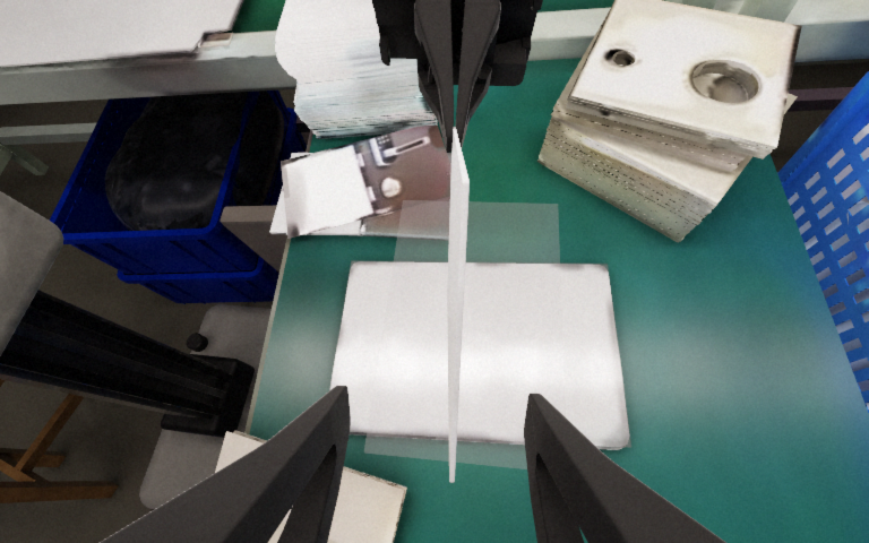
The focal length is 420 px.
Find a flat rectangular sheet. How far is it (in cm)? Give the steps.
Location: (590, 312)
Edge pixels: (577, 262), (600, 445)
Size in the image = √((600 − 577)² + (445 − 262)²) = 184 px
Real size ≈ 16.5 cm
Distance from the camera = focal length × real size ÷ size in the image = 420 × 16.5 ÷ 184 = 37.7 cm
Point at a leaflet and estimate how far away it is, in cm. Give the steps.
Location: (371, 170)
Edge pixels: (284, 200), (447, 158)
Size in the image = √((447 − 284)² + (200 − 158)²) = 168 px
Real size ≈ 19.5 cm
Distance from the camera = focal length × real size ÷ size in the image = 420 × 19.5 ÷ 168 = 48.8 cm
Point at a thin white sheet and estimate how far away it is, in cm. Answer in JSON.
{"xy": [463, 199], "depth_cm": 11.2}
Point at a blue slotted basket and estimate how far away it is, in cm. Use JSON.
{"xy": [826, 135], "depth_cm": 51.7}
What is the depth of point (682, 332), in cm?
38.9
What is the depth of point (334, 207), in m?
0.476
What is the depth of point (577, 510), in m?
0.073
